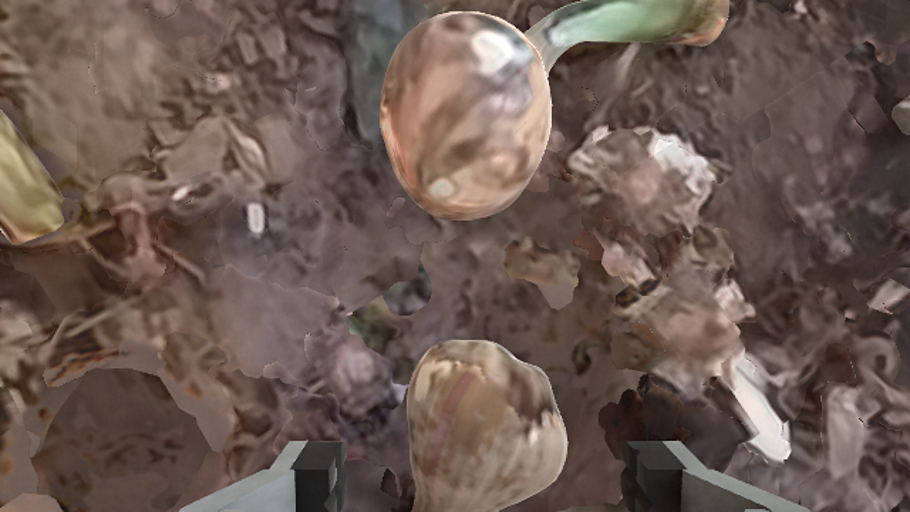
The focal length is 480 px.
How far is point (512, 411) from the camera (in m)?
0.131
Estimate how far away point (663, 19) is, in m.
0.144
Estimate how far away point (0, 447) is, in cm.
13.3
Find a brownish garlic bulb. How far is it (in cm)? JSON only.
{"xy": [486, 450], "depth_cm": 12.8}
